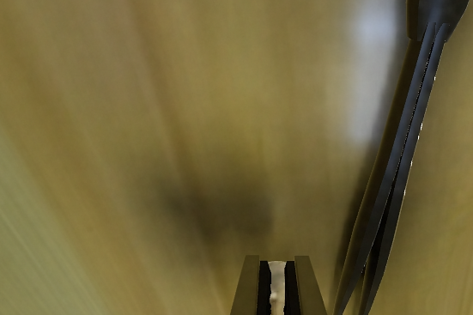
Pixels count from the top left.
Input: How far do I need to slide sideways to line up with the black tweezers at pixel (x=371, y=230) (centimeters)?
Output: right 2.8
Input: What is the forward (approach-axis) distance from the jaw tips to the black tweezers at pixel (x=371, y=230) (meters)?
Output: 0.012
